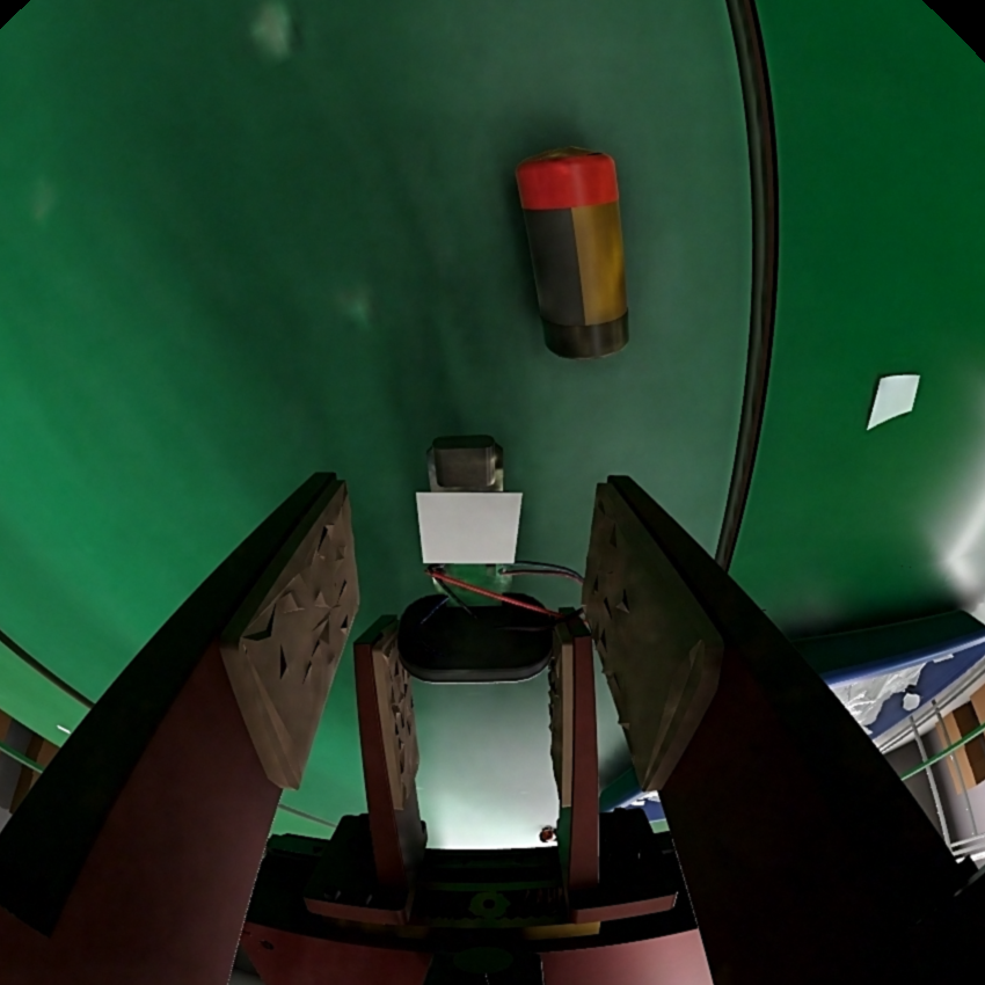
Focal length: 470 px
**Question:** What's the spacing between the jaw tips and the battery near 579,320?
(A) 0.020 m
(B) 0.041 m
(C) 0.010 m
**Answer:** B

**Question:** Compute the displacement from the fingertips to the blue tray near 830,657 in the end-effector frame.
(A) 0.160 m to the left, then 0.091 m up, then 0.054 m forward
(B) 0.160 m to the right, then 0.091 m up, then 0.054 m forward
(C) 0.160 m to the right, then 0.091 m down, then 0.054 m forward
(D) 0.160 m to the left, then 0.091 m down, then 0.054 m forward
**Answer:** C

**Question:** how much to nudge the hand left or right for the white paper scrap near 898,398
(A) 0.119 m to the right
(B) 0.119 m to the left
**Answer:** A

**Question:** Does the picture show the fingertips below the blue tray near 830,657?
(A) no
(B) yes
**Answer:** A

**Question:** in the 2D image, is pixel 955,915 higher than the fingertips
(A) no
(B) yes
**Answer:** A

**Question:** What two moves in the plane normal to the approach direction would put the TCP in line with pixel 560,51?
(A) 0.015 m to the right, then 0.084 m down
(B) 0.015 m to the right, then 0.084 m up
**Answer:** B

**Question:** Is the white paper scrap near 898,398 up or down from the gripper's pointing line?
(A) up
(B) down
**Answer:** A

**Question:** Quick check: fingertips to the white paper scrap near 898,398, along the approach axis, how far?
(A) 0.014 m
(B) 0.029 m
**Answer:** B

